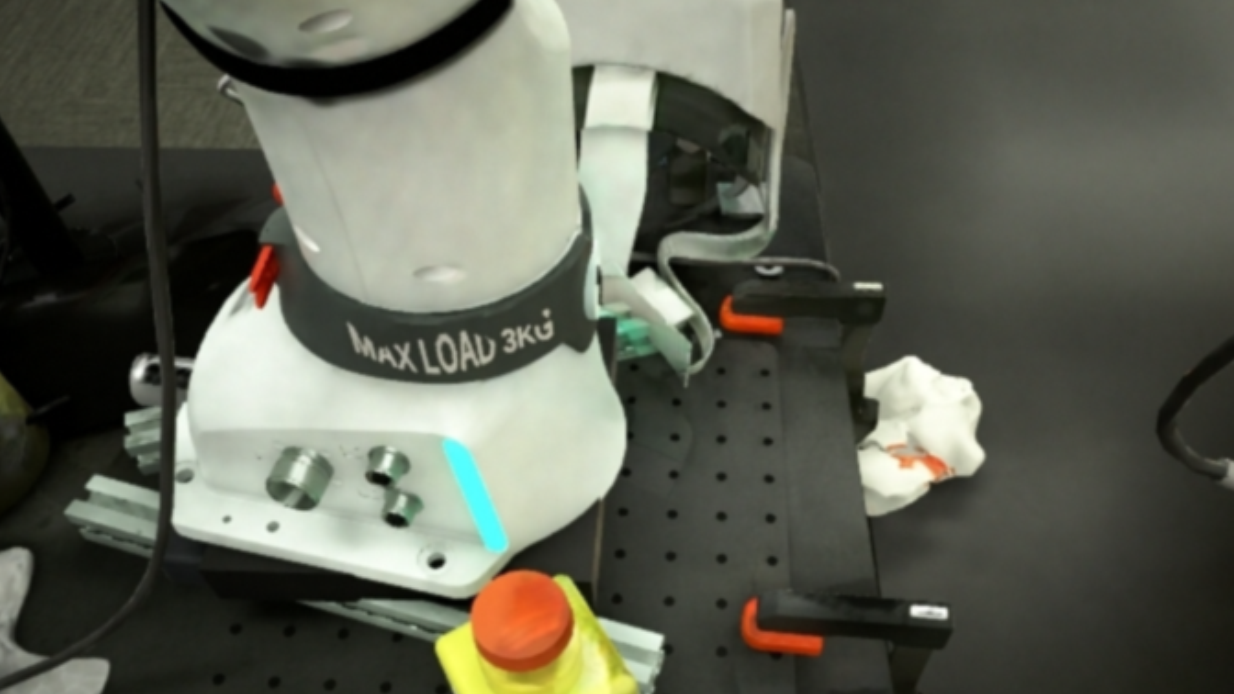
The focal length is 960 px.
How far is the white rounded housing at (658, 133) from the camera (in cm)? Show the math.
Physical size: about 11.7 cm
Edges: (580, 156), (787, 96)
Apparent size = sqrt((787 - 580)^2 + (156 - 96)^2) = 216 px
Depth = focal length * physical size / apparent size = 960 * 11.7 / 216 = 52.0 cm
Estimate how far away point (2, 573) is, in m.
0.482
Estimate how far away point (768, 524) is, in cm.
51.5
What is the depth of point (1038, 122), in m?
1.029
